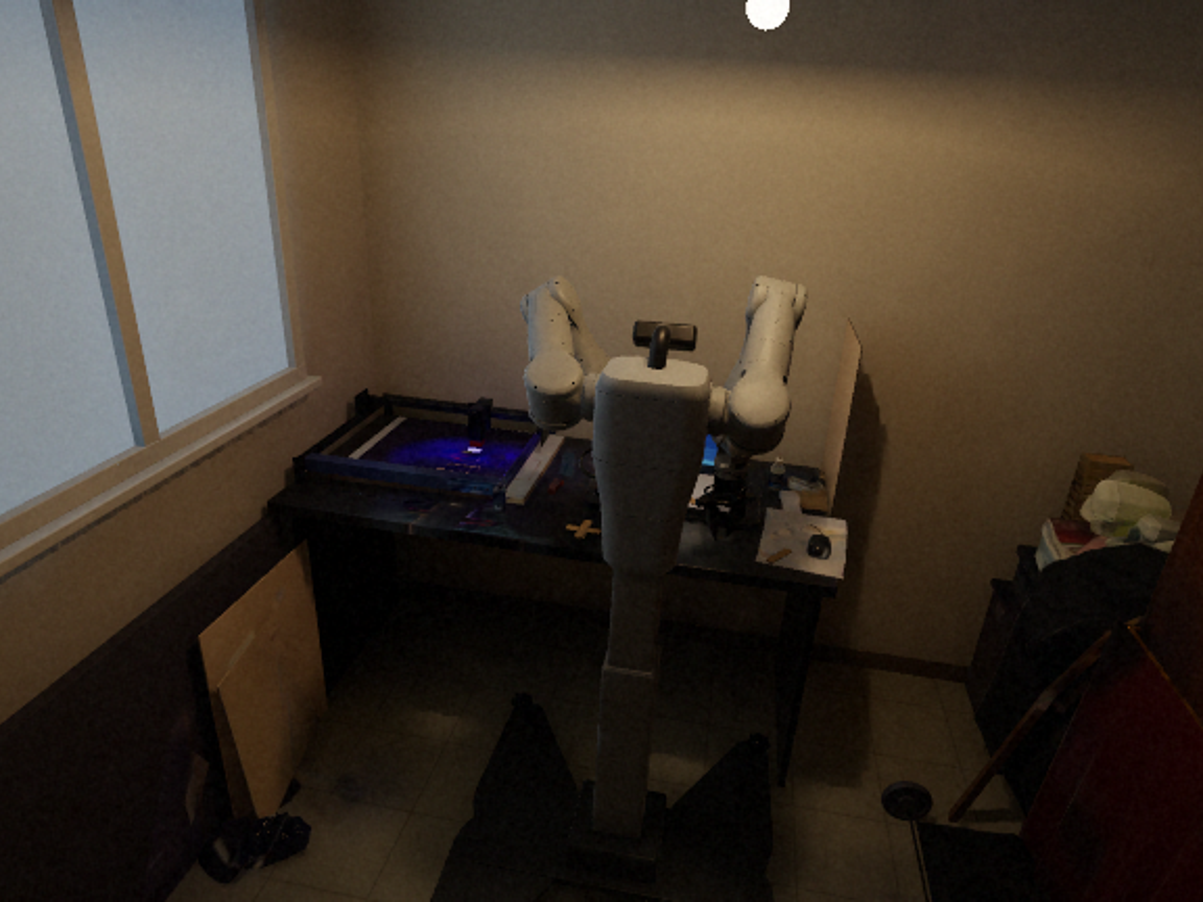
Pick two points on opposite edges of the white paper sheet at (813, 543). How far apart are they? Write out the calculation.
Physical size: about 20.9 cm
Endpoints: (762, 533), (845, 550)
Apparent size = sqrt((845 - 762)^2 + (550 - 533)^2) = 85 px
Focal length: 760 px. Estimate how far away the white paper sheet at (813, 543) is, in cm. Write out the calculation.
Distance = focal length * physical size / apparent size = 760 * 20.9 / 85 = 186.9 cm
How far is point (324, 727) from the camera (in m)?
2.280
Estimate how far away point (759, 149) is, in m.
2.090
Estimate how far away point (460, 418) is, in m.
2.575
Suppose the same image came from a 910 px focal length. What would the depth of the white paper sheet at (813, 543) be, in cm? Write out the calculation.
Distance = focal length * physical size / apparent size = 910 * 20.9 / 85 = 223.8 cm
